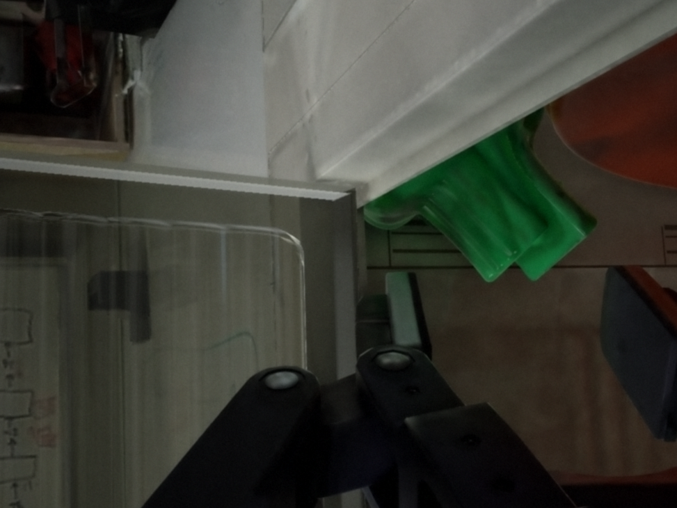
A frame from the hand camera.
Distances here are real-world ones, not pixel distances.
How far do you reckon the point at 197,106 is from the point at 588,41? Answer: Somewhere around 1.380 m.
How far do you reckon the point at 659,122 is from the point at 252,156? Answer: Somewhere around 0.995 m.
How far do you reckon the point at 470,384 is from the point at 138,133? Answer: Somewhere around 1.778 m.
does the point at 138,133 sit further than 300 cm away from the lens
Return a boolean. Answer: false
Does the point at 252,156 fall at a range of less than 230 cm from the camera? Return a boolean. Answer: true
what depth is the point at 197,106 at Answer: 1.416 m from the camera.
